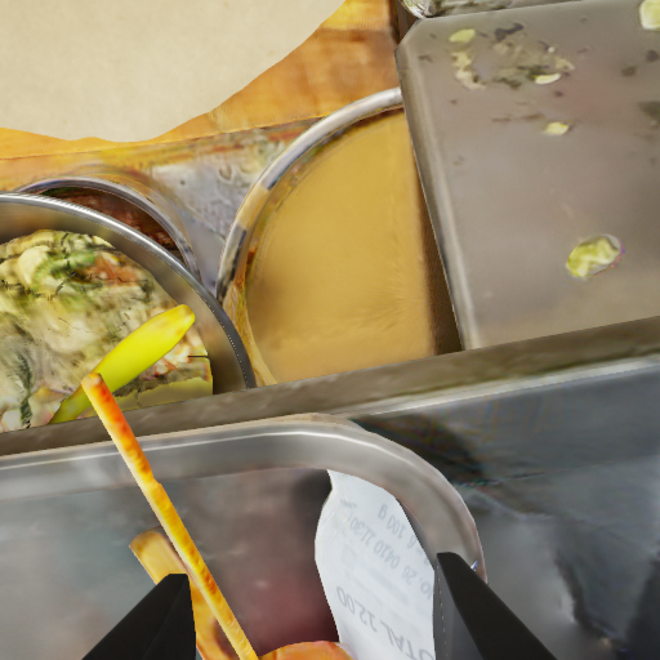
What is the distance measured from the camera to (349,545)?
0.204 m

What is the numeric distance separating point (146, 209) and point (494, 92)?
230 millimetres

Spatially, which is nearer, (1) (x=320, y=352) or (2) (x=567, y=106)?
(2) (x=567, y=106)

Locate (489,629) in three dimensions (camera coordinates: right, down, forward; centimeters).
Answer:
(1.7, 3.2, 8.3)

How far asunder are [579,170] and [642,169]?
0.028 metres

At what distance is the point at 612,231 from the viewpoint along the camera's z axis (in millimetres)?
344

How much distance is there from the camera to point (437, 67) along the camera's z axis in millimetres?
428

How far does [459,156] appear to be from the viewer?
0.386m

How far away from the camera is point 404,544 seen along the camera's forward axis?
0.189m

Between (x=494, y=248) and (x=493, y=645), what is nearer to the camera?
(x=493, y=645)

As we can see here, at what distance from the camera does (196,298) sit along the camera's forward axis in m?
0.495

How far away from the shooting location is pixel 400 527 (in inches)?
7.54

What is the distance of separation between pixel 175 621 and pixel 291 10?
0.484 meters

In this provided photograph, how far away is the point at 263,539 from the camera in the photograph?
0.740 feet

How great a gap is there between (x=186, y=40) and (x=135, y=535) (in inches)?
15.53

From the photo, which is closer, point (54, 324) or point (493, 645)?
point (493, 645)

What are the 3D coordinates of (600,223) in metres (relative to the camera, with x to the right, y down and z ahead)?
(0.120, -0.047, 0.348)

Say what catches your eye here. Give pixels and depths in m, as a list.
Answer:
- yellow utensil [115, 373]: 0.511 m
- skewer [166, 513]: 0.168 m
- chopped vegetable filling [72, 349]: 0.525 m
- wooden cutting board [355, 61]: 0.532 m
- metal mixing bowl [58, 215]: 0.473 m
